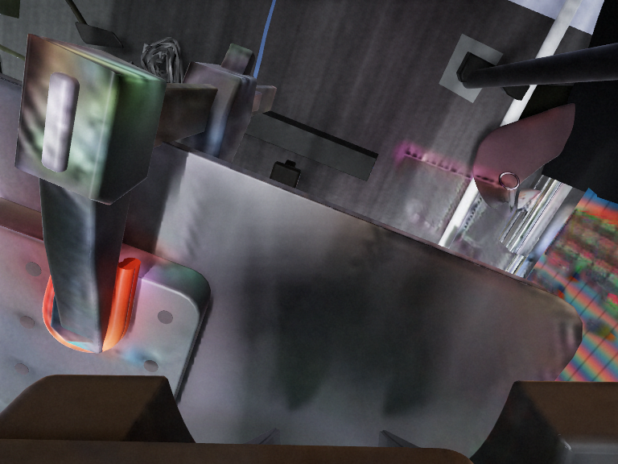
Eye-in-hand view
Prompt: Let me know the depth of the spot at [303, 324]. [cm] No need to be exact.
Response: 15

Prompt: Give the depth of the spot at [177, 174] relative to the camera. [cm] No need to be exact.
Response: 13

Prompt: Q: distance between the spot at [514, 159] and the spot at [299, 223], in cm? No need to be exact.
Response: 86

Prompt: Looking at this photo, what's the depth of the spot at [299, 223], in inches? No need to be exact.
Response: 5

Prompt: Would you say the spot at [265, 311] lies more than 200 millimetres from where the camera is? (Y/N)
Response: N

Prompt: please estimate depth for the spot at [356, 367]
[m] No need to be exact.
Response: 0.15

